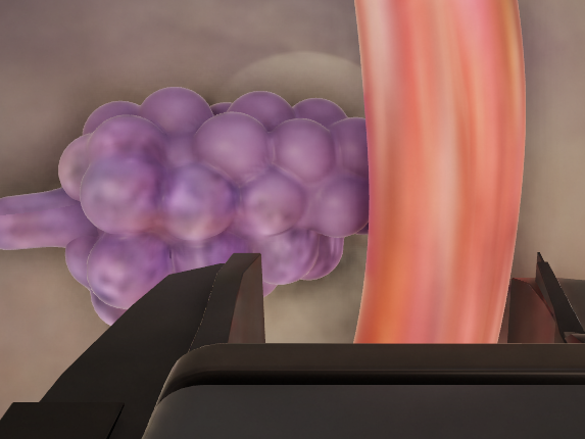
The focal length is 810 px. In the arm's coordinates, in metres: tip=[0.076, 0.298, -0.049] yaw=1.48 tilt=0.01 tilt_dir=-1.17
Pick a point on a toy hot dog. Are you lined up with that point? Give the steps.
Toy hot dog: at (459, 160)
Going straight down, the gripper lands at: (388, 252)
Offset right in the image: about 0.010 m
Offset up in the image: about 0.018 m
Image right, in the arm's axes = (cos(yaw), sin(yaw)) = (cos(1.48), sin(1.48)) = (0.091, 0.996)
Image up, in the arm's axes = (-sin(yaw), cos(yaw)) = (-0.996, 0.091)
Move = offset right * image right + offset up * image up = 0.010 * (0.091, 0.996) + 0.018 * (-0.996, 0.091) = (-0.017, 0.012) m
Goal = tip + move = (0.076, 0.298) + (-0.017, 0.012) = (0.059, 0.310) m
Length of the move = sqrt((-0.017)^2 + 0.012^2) = 0.021 m
Lined up (within 0.02 m)? 0.021 >= 0.02, so no
